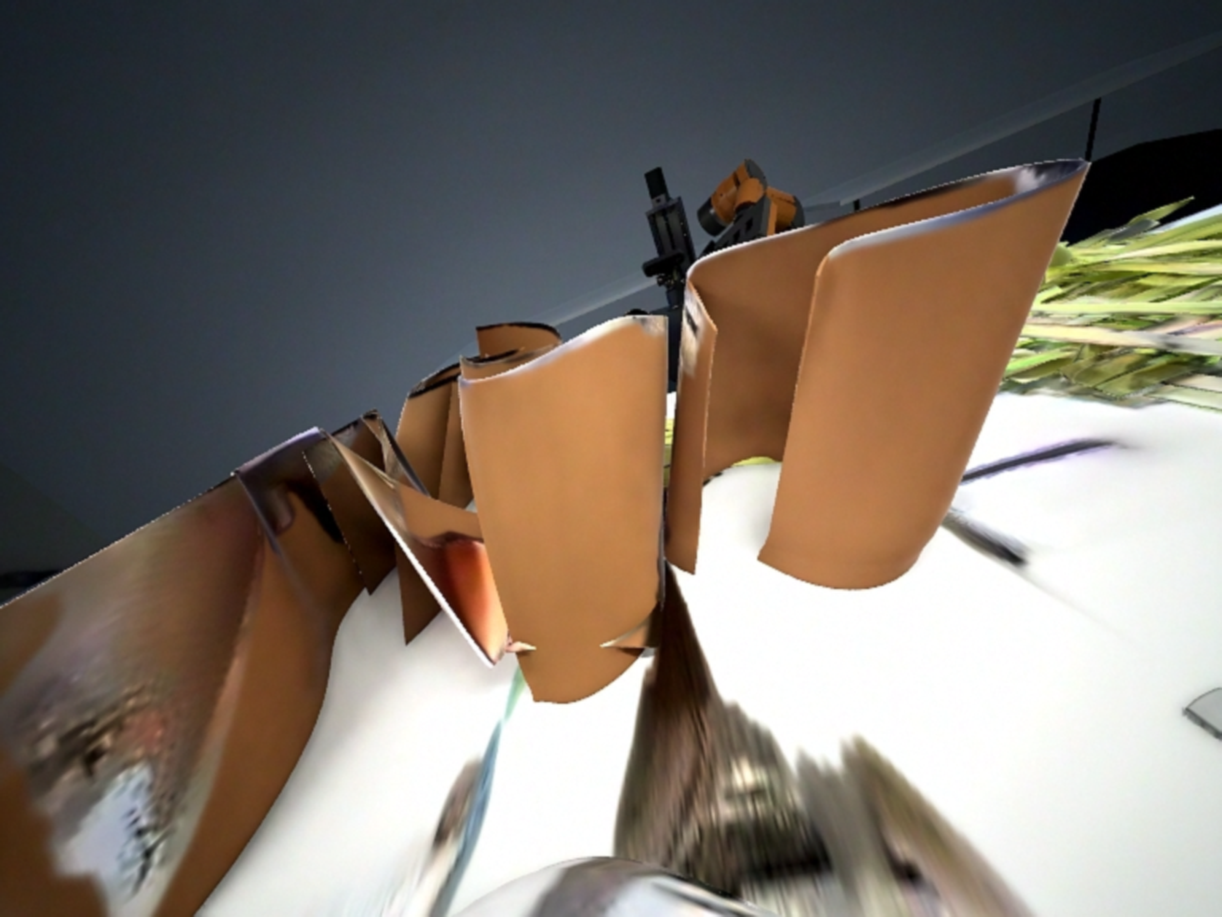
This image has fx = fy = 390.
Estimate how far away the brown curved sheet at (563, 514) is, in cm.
41.4
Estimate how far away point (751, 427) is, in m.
0.607
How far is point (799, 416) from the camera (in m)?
0.414
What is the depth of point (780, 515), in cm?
44.9
